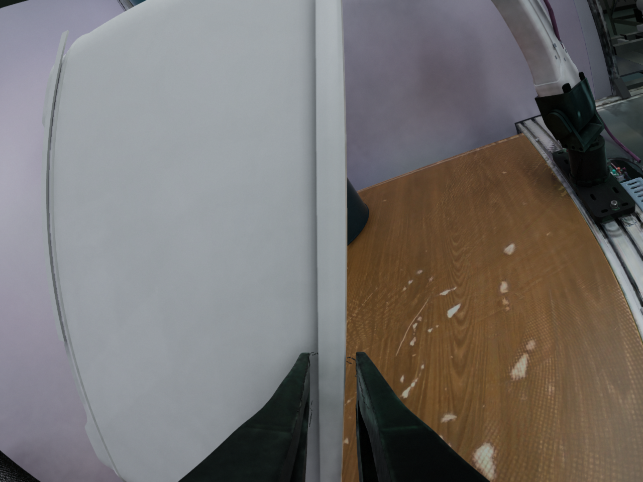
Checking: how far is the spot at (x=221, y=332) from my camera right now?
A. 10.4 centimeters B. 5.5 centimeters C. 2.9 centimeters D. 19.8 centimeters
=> A
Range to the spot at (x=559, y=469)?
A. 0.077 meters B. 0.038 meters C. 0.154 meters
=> C
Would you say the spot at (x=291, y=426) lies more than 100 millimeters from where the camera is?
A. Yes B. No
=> B
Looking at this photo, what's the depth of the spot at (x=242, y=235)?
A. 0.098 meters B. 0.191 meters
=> A
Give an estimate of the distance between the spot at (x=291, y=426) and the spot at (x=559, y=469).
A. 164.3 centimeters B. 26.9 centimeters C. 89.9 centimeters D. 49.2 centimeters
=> B
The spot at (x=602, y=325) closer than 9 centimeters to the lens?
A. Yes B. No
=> B
